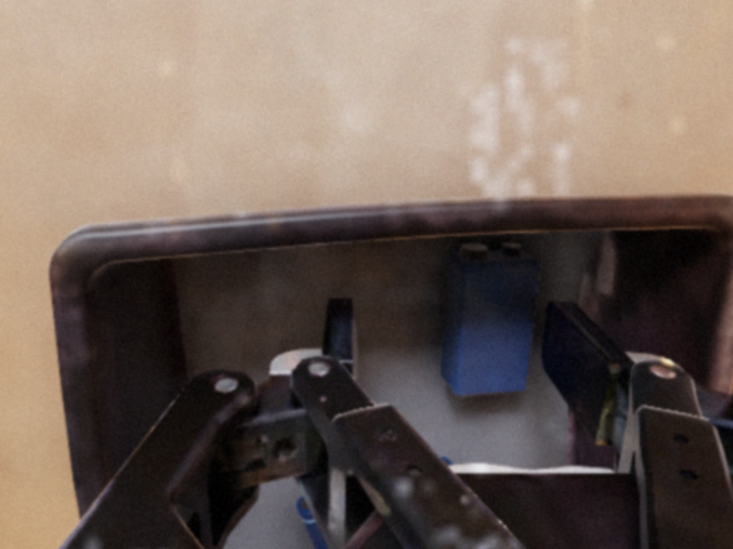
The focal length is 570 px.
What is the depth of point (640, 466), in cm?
8.9
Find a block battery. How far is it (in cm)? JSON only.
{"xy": [482, 296], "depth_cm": 17.5}
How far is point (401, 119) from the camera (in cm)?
17.3
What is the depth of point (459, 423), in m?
0.203
